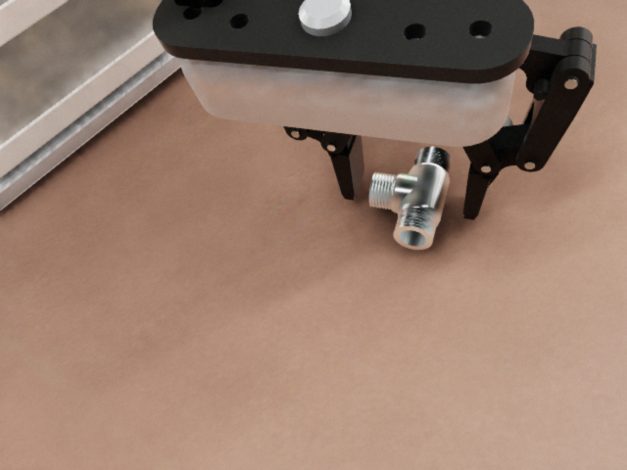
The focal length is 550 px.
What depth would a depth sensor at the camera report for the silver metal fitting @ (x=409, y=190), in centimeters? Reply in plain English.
28.9 cm from the camera.
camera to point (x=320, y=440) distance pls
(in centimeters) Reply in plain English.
Around 24.4 cm.
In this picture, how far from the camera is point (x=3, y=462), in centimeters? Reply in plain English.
25.8 cm.
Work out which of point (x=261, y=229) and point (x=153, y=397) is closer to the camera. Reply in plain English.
The closer one is point (x=153, y=397).
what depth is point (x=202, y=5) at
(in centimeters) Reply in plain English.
Roughly 14.1 cm.
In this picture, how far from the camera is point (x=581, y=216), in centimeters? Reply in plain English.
Looks like 29.1 cm.
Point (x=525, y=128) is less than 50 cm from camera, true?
Yep.
